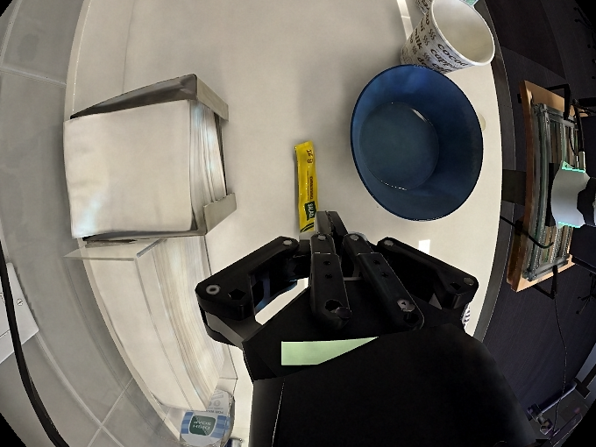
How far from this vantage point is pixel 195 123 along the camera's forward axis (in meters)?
0.207

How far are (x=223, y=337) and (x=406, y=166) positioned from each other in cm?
29.2

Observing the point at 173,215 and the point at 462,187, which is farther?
the point at 462,187

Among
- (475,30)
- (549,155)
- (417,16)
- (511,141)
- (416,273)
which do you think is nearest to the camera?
(416,273)

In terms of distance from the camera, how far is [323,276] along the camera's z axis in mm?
91

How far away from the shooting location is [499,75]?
1.006 m

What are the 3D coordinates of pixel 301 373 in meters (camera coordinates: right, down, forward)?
(0.001, 0.032, 0.046)

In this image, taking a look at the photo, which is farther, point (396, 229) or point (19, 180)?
point (396, 229)

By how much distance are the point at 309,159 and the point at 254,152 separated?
0.069 metres

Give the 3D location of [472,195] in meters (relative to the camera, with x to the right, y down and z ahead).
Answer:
(0.271, -0.040, 0.309)

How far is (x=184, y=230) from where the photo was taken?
8.23 inches

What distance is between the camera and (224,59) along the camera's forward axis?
25.5 centimetres

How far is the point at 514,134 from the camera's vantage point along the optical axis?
3.613ft

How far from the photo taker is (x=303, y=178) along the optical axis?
0.287 metres

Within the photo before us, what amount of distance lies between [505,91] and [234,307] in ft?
6.295

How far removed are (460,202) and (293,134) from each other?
0.717ft

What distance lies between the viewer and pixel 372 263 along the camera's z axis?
100 mm
